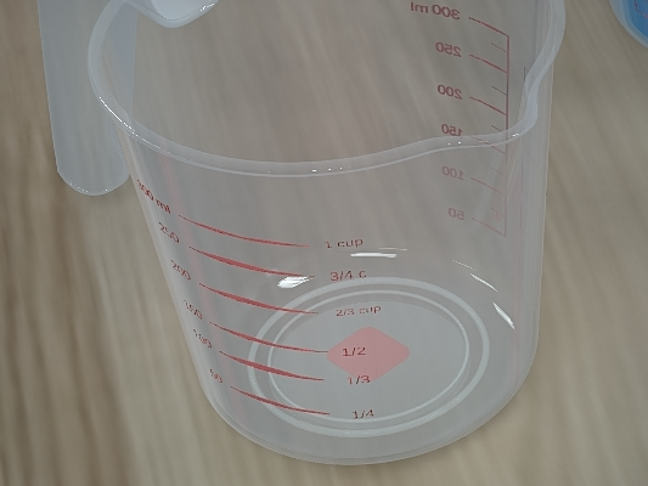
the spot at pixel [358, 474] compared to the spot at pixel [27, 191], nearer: the spot at pixel [358, 474]
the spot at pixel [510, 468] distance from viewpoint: 57.2 centimeters
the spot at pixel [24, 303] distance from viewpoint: 63.3 centimeters
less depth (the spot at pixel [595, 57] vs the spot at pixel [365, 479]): the spot at pixel [365, 479]
